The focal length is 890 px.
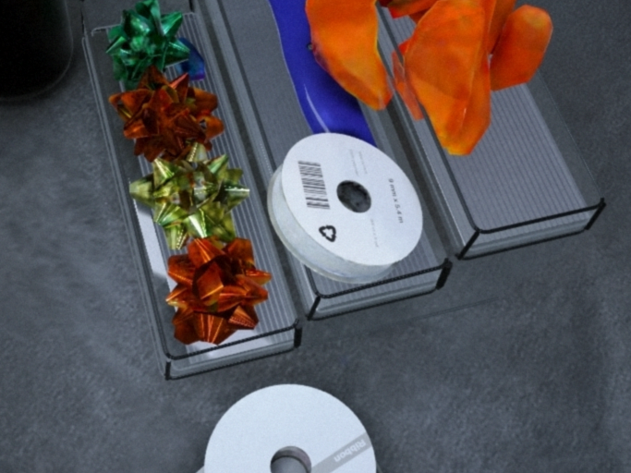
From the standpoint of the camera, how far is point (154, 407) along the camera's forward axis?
473 mm

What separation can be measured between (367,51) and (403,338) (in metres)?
0.163

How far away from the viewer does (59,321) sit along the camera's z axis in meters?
0.492

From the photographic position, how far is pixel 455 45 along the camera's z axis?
43.6 cm

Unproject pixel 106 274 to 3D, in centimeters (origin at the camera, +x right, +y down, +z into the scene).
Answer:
(-12.1, 2.2, 51.1)

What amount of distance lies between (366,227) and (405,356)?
0.301 ft

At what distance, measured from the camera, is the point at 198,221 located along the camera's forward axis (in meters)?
0.492

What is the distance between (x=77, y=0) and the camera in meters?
0.603

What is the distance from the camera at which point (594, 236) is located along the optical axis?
0.554 metres

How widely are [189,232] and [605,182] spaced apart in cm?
27.1

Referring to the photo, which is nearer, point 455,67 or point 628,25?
point 455,67

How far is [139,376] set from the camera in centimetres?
48.1

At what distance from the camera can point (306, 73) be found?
0.522 m

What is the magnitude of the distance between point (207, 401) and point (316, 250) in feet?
0.354

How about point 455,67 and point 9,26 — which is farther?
point 9,26

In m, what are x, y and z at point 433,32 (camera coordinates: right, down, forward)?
(0.058, -0.100, 0.436)

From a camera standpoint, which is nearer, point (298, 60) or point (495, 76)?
point (495, 76)
